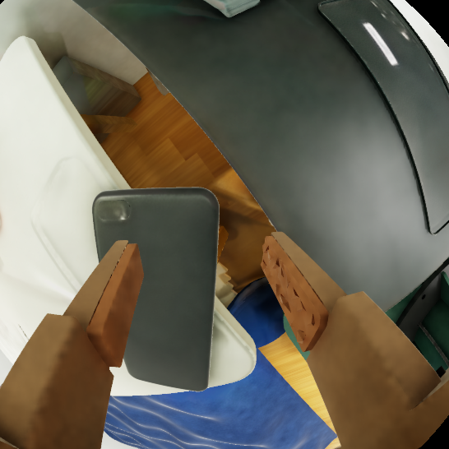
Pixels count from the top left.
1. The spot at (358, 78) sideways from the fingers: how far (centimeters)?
9.5 cm to the right, approximately.
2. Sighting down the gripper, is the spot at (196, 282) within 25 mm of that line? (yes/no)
no
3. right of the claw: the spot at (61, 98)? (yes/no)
no
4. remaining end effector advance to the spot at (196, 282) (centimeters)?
About 3.9 cm, forward only.
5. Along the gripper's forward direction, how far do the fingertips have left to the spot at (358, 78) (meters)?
Roughly 0.045 m.
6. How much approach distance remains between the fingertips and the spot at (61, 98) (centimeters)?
9.2 cm from the fingertips.
